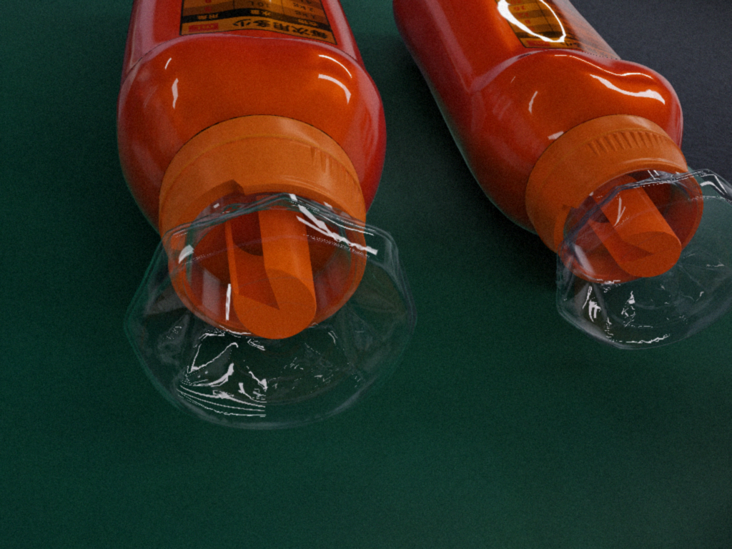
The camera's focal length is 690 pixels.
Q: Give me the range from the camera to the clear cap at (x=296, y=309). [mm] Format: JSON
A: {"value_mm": 149}
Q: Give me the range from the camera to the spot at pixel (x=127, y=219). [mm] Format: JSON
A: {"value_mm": 234}
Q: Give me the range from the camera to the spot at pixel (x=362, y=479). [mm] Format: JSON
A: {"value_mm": 172}
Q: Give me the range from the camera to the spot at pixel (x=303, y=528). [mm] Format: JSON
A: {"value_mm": 158}
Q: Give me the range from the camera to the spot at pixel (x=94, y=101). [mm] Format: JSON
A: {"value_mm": 293}
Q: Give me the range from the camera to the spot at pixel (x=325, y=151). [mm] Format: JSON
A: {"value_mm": 176}
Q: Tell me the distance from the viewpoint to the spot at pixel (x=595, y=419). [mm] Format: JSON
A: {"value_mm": 206}
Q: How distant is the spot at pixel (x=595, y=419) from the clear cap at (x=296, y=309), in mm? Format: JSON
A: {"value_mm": 107}
